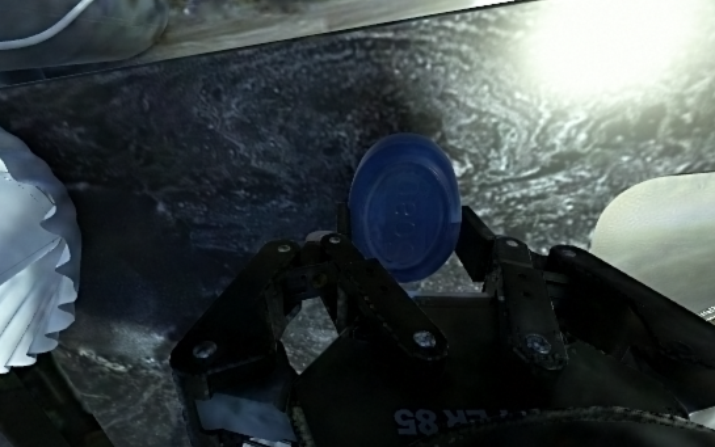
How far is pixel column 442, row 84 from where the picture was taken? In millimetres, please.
Around 157 mm.
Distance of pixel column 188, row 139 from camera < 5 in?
No.
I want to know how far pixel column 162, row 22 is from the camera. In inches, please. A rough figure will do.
Roughly 34 in from the viewpoint.
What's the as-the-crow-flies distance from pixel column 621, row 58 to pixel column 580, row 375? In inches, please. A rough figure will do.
6 in
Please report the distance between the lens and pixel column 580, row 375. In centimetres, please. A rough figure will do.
8 cm, roughly.
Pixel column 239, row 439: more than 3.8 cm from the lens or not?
Yes.
